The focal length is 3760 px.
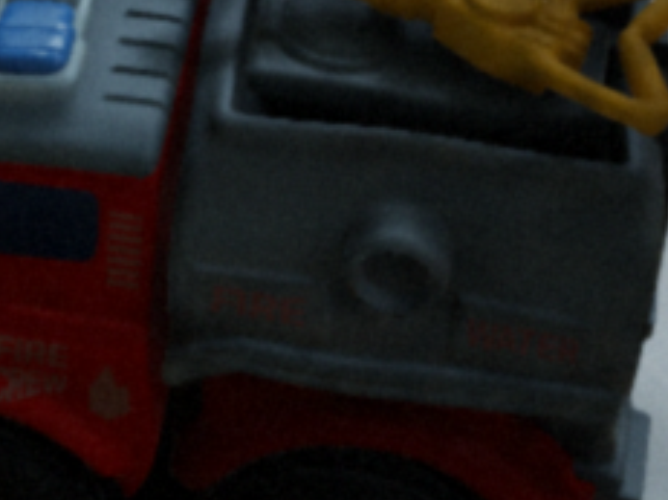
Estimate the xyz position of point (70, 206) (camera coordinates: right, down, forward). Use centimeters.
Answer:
(-2.6, -0.4, 37.8)

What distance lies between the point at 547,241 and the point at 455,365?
1.7 centimetres

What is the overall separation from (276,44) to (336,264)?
24 mm

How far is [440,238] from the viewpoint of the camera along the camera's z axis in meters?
0.38

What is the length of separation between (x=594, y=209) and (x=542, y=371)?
1.8cm

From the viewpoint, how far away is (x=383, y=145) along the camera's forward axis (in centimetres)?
37.4

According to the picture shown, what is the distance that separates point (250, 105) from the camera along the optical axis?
38.8cm

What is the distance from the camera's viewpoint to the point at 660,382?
1.479 ft

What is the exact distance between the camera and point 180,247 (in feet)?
1.24

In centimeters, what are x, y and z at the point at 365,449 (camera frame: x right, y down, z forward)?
(0.3, 2.1, 39.8)

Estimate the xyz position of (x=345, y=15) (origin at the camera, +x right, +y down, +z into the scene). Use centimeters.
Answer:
(0.1, -2.4, 38.4)

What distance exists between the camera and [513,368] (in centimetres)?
38.1

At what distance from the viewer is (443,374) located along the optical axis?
381mm

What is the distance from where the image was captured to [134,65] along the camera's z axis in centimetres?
38.1

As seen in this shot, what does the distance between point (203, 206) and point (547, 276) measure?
0.04m

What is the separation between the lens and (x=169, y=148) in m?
0.38
